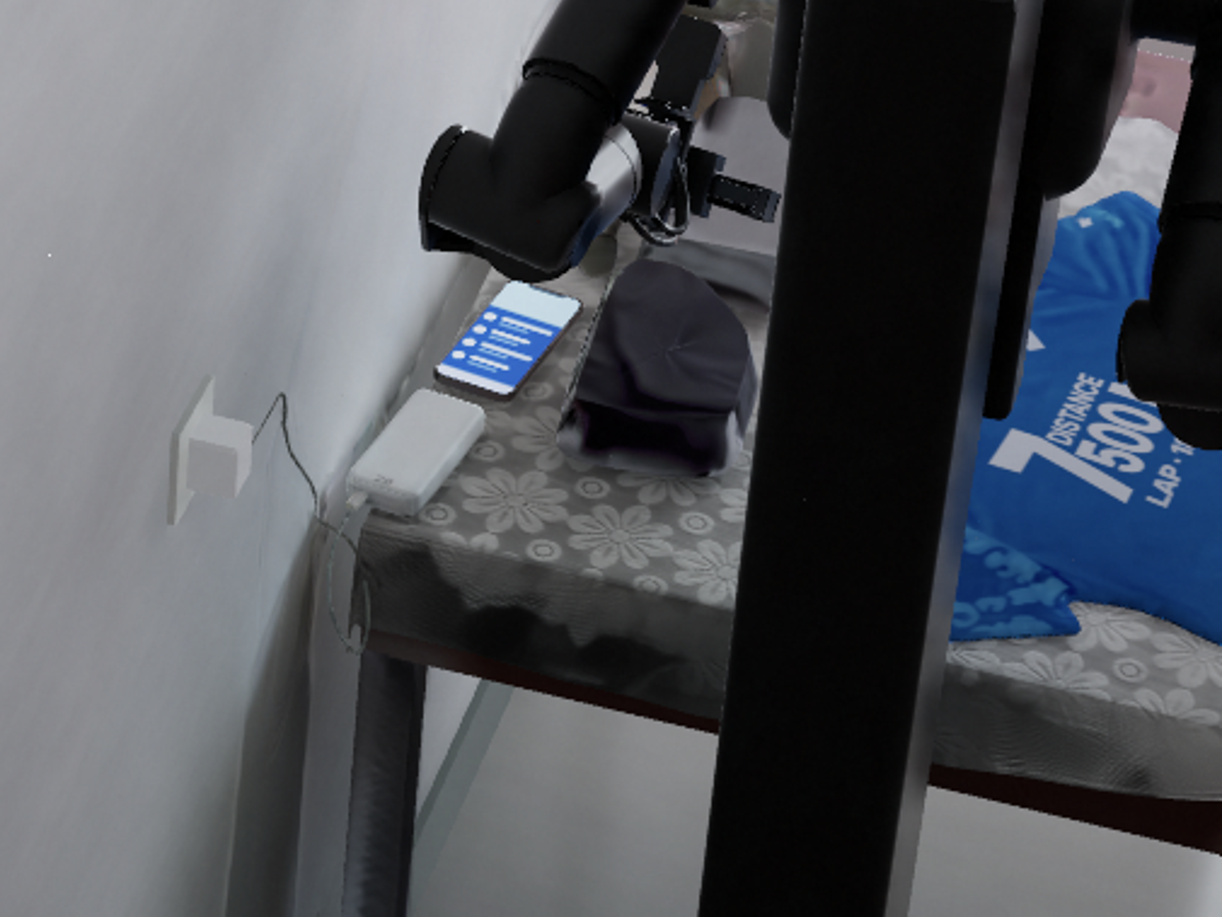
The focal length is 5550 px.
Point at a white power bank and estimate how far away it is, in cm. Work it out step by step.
Location: (417, 468)
Edges: (384, 428), (447, 478)
Apparent size = sqrt((447 - 384)^2 + (478 - 428)^2) = 80 px
Actual size: about 7.1 cm
Distance = focal length * actual size / apparent size = 5550 * 7.1 / 80 = 492.6 cm
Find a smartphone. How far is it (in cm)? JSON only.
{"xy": [492, 352], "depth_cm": 485.4}
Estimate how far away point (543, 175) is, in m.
4.142
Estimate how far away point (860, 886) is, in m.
4.356
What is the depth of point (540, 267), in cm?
417.4
